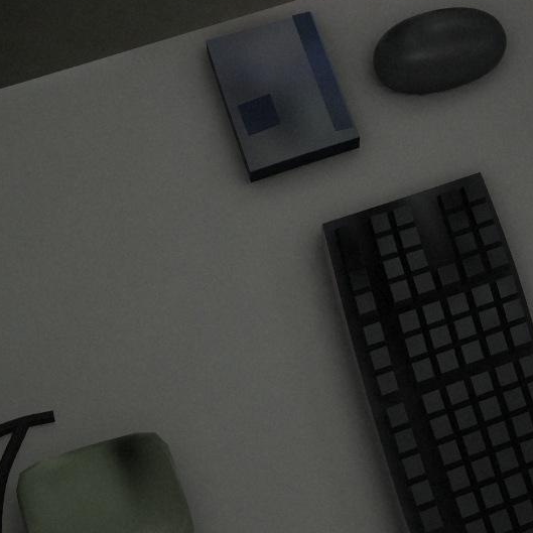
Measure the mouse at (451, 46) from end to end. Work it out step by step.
True size: about 9.6 cm
Opposite edges: (373, 66), (505, 33)
Size in the image = sqrt((505 - 373)^2 + (66 - 33)^2) = 136 px
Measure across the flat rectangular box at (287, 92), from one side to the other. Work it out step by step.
True size: about 8.0 cm
Opposite edges: (226, 112), (336, 76)
Size in the image = sqrt((336 - 226)^2 + (112 - 76)^2) = 116 px
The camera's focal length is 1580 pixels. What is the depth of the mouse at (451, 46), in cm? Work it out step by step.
Distance = focal length * true size / size in the image = 1580 * 9.6 / 136 = 111.5 cm
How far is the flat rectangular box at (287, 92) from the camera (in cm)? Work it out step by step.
Distance = focal length * true size / size in the image = 1580 * 8.0 / 116 = 109.0 cm
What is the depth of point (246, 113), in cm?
107.7
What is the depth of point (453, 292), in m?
1.010
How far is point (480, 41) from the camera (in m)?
1.092
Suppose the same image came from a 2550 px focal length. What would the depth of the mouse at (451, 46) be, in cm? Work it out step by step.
Distance = focal length * true size / size in the image = 2550 * 9.6 / 136 = 180.0 cm
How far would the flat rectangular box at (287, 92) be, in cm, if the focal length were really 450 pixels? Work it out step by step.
Distance = focal length * true size / size in the image = 450 * 8.0 / 116 = 31.0 cm
